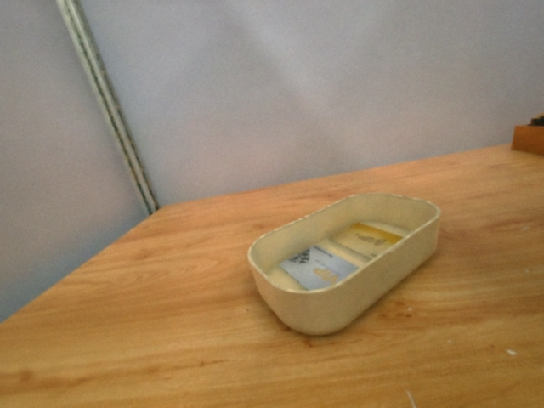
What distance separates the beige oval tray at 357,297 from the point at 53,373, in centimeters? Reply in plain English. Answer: Estimated: 24.0 cm.
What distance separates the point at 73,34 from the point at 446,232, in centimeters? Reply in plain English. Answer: Estimated: 74.3 cm.
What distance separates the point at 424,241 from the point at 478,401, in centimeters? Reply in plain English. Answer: Estimated: 10.7 cm.
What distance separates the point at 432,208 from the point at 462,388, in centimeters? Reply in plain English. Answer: Estimated: 14.8 cm.
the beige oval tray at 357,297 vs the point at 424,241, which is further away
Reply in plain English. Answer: The point at 424,241 is the farther one.
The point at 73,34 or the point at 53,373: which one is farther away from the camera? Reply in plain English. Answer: The point at 73,34 is further away.
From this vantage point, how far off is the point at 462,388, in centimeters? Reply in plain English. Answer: The point at 462,388 sits about 11.3 cm away.
